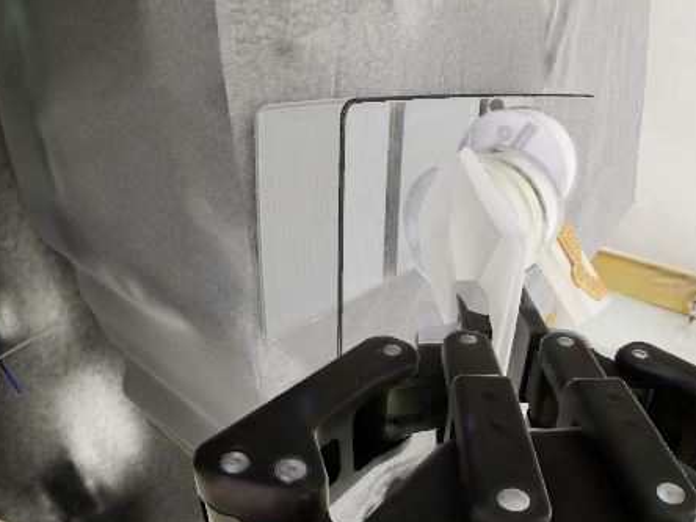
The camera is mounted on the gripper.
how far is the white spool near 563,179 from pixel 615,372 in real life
23.0cm

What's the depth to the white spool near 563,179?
32.1cm

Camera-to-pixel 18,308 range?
82.2cm

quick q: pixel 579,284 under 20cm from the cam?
no

